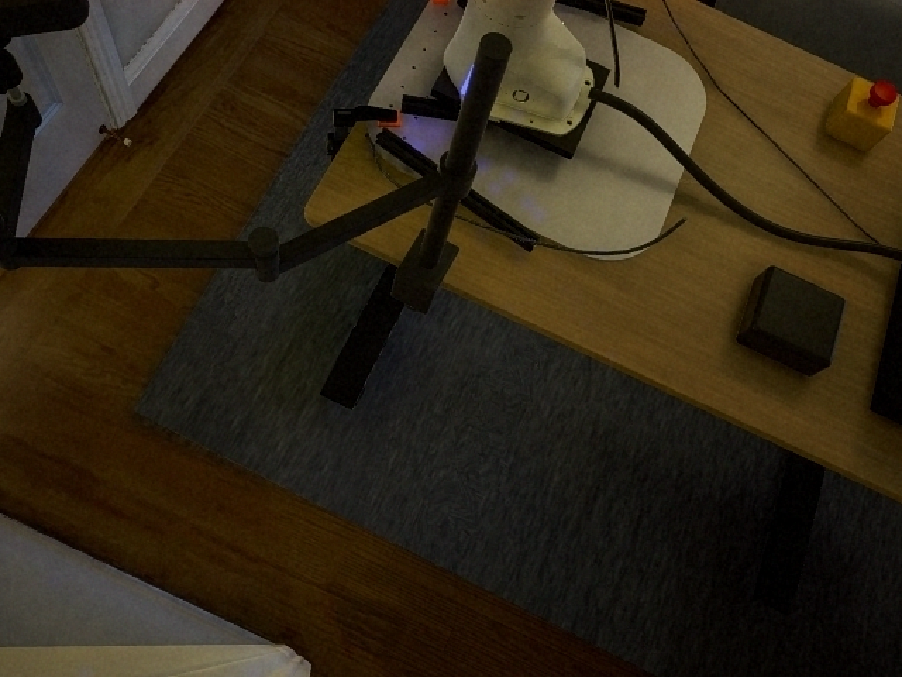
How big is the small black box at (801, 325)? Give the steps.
Physical size ≈ 12.8 cm
Opposite edges: (747, 300), (836, 342)
Size in the image = √((836 - 747)² + (342 - 300)²) = 98 px
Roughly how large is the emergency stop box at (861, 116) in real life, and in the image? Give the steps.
Physical size ≈ 9.8 cm
Opposite edges: (853, 146), (871, 83)
Size in the image = √((871 - 853)² + (146 - 83)²) = 66 px
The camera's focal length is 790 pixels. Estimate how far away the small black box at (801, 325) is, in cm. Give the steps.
Depth = focal length · physical size / size in the image = 790 · 12.8 / 98 = 103.2 cm
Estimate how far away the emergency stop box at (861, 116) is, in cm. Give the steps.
Depth = focal length · physical size / size in the image = 790 · 9.8 / 66 = 117.3 cm
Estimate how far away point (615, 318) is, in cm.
108.8
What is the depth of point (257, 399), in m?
1.765
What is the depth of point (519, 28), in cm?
101.2
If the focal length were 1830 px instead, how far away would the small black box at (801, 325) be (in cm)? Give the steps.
Depth = focal length · physical size / size in the image = 1830 · 12.8 / 98 = 239.0 cm
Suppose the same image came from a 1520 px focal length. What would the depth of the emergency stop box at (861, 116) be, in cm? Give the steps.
Depth = focal length · physical size / size in the image = 1520 · 9.8 / 66 = 225.7 cm
